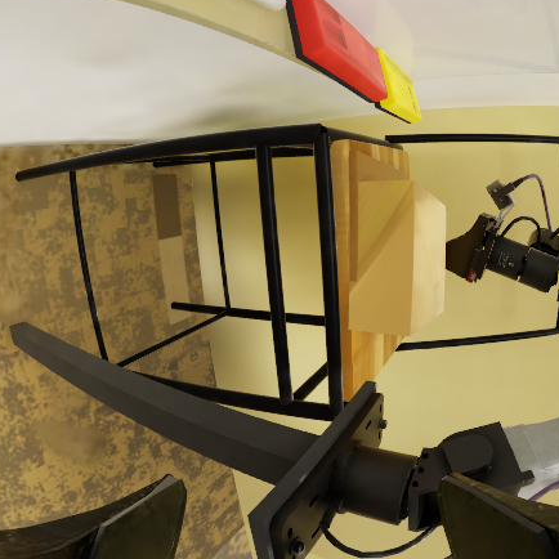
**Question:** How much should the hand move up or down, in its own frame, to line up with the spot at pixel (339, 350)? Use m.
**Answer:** 0.17 m down

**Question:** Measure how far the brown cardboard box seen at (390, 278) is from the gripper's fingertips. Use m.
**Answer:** approximately 0.31 m

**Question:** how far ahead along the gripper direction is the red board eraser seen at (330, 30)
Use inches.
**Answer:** approximately 9 in

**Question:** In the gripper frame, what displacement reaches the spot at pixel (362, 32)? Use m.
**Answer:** 0.06 m to the right; 0.17 m up; 0.32 m forward

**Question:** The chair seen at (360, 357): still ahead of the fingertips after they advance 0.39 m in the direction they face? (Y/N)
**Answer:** N

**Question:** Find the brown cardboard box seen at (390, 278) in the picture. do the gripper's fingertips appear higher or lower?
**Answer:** lower

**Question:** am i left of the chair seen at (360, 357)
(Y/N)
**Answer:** Y

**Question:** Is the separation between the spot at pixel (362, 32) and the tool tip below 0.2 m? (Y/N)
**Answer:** N

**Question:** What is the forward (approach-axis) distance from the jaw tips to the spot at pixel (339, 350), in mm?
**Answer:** approximately 283 mm

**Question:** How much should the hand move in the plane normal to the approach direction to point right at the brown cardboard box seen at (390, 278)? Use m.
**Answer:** 0.09 m to the right; 0.07 m down

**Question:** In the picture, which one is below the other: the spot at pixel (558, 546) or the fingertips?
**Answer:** the spot at pixel (558, 546)

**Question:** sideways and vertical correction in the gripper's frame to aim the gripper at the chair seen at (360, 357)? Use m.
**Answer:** 0.07 m to the right; 0.19 m down

